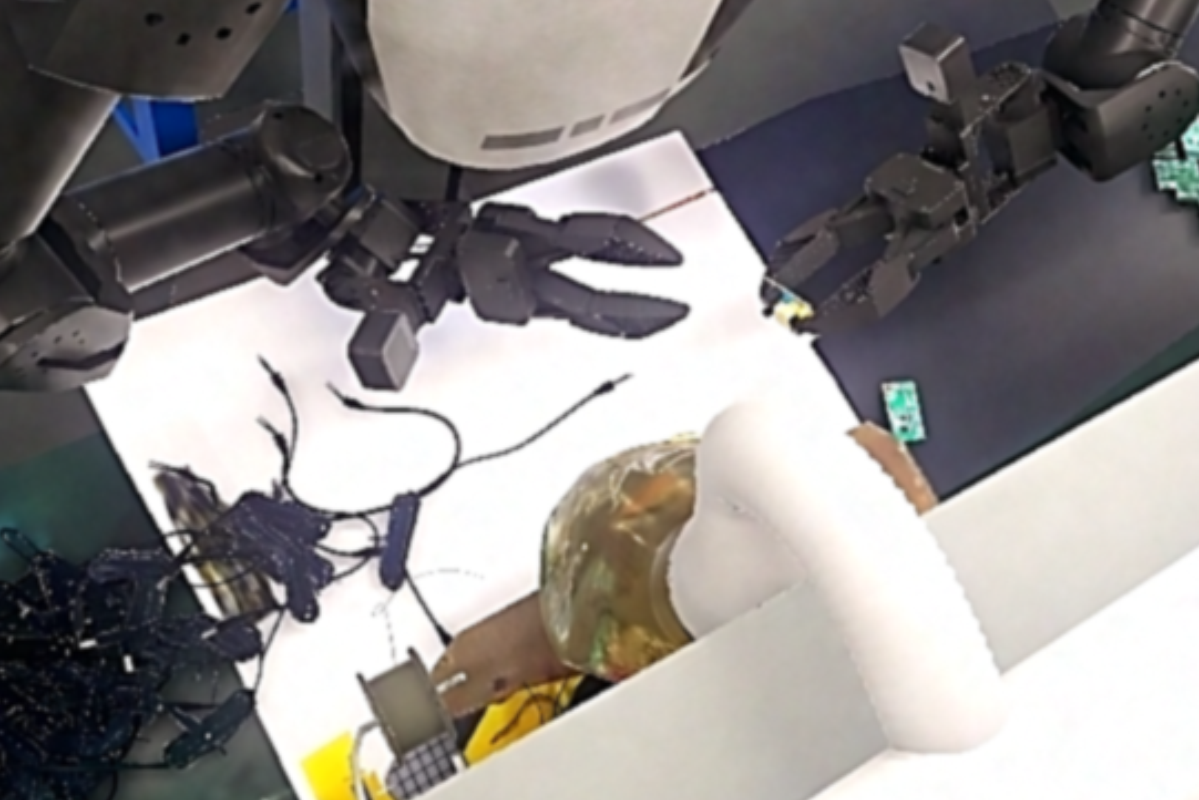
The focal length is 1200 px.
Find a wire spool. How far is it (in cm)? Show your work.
Position in the image: (404, 714)
Edges: (379, 721), (438, 691)
Size in the image = sqrt((438 - 379)^2 + (721 - 691)^2) = 66 px
Real size: about 3.1 cm
Distance = focal length * real size / size in the image = 1200 * 3.1 / 66 = 56.4 cm
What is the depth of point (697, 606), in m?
0.648
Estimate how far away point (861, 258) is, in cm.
122.7
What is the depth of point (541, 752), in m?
0.553
